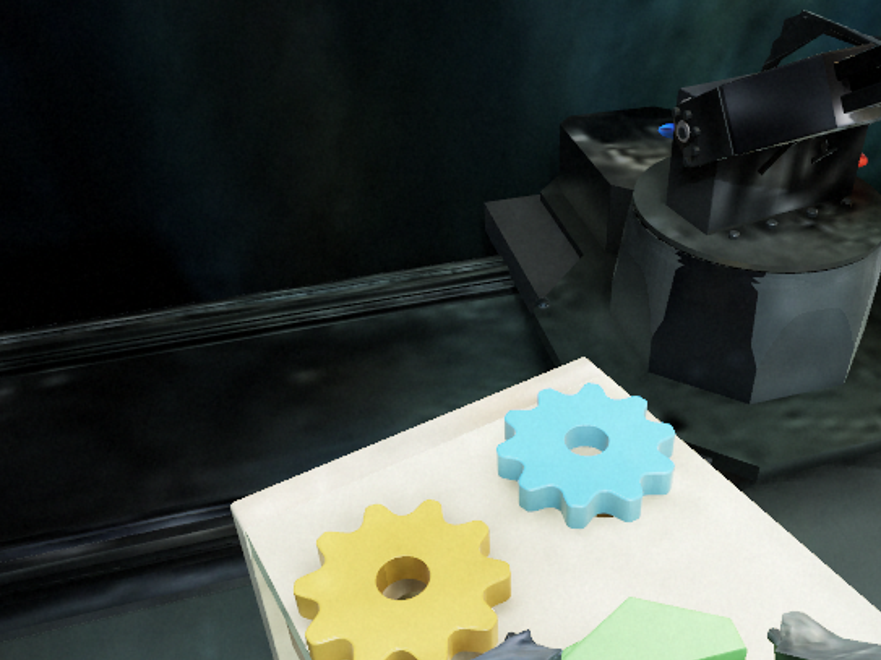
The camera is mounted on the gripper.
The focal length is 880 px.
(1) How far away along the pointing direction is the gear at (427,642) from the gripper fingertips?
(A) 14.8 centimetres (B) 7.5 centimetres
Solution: (B)
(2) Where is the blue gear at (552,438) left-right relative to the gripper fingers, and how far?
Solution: 1.2 centimetres to the left
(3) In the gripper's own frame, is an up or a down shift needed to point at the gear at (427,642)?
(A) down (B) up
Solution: (A)
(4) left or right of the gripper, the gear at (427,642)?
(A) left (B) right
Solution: (A)
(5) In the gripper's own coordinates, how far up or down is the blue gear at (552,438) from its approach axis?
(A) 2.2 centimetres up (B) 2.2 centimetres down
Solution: (B)
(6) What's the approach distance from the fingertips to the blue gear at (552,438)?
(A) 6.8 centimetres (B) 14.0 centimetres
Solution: (B)
